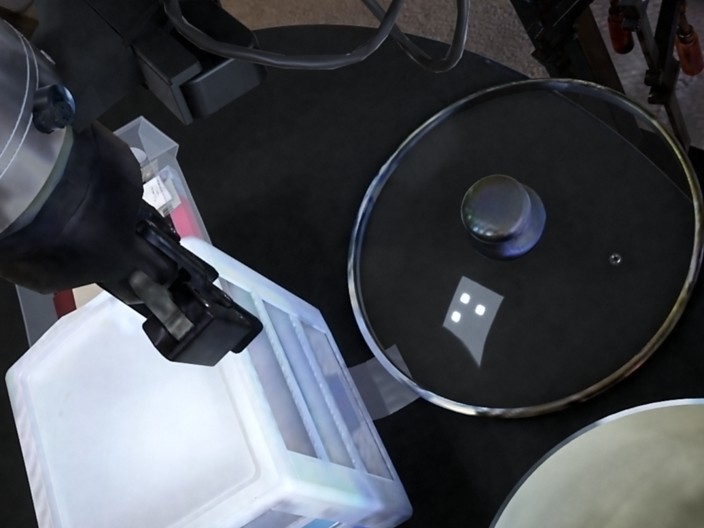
Estimate the distance from the camera to the glass pan lid at (482, 284). Give it in cm. Round it. Reply in plain English.

Estimated at 64 cm.

Depth of point (702, 330) from the viewer, in cm? Round it. Reply in plain English.

Estimated at 58 cm.

Give me the depth of point (300, 478). Give it in cm. Round it. Reply in plain English.

Somewhere near 51 cm.

Please tell me the depth of point (89, 258) as seen from the camera. Give it in cm. Round it. Reply in plain English.

The depth is 34 cm.

camera to point (234, 26) distance pls
Give it in cm. Round it. Reply in plain English.

31 cm, roughly.

